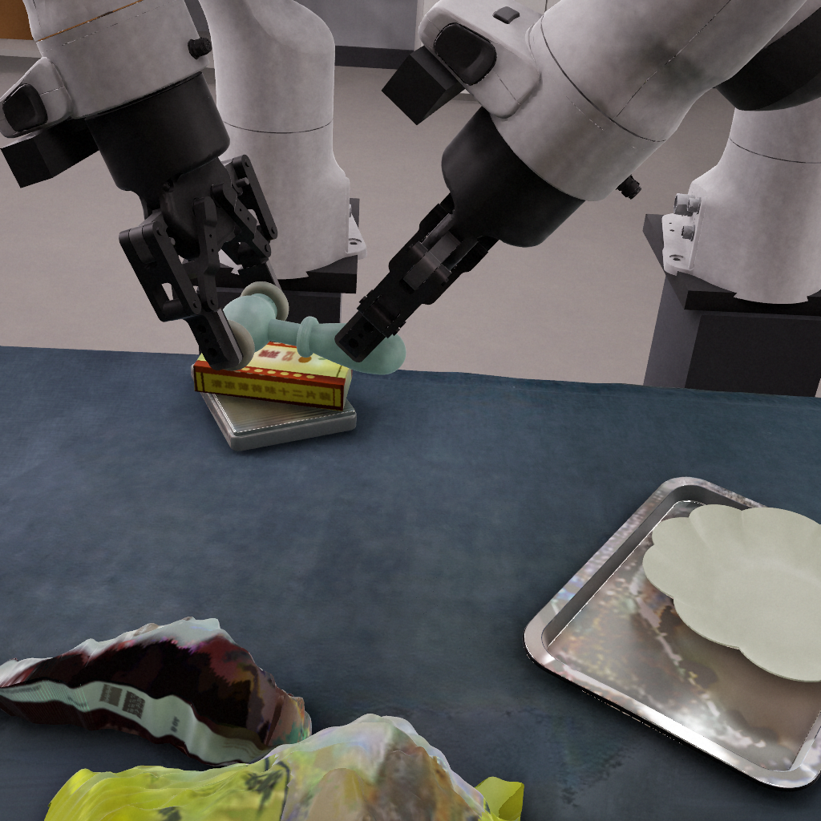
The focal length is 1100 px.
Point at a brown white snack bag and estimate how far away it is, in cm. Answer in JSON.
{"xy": [140, 687], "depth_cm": 57.1}
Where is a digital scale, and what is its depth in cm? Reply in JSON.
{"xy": [275, 419], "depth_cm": 84.1}
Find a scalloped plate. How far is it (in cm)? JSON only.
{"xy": [774, 596], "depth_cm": 71.9}
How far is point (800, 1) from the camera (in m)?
0.486
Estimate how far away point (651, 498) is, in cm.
79.7
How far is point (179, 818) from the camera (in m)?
0.454
